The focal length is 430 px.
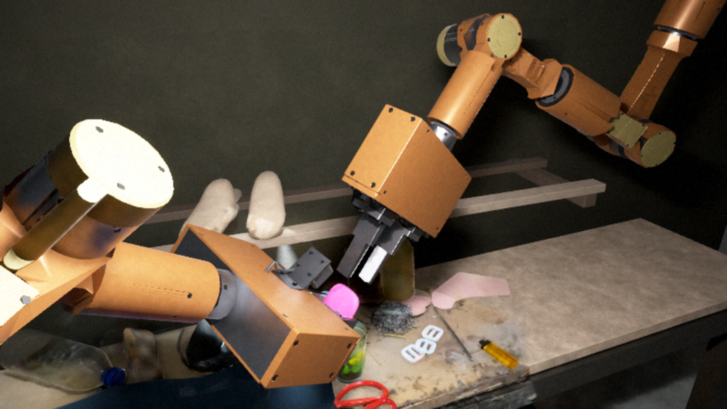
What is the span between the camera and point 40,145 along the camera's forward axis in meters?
0.804

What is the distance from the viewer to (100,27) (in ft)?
2.531

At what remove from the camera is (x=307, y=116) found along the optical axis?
0.955m

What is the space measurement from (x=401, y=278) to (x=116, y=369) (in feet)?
1.858

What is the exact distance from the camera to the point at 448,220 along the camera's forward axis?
1190mm

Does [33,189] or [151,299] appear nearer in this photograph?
[33,189]

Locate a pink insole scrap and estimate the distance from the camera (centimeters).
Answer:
(416, 309), 93.8 centimeters

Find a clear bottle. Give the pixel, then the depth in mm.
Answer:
(73, 370), 755 mm

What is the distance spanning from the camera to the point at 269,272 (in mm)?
369

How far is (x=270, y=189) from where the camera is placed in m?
0.827

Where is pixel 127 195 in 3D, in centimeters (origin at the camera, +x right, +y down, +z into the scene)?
(-9.8, -0.4, 17.8)

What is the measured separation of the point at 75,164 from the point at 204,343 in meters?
0.707

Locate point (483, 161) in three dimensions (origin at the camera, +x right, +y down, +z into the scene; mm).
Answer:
(322, -116, 1159)

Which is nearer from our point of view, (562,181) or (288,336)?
(288,336)

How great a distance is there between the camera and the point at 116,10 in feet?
2.528

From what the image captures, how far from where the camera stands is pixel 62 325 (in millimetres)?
937

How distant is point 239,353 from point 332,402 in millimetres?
475

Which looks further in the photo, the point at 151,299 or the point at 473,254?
the point at 473,254

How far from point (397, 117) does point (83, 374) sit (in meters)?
0.741
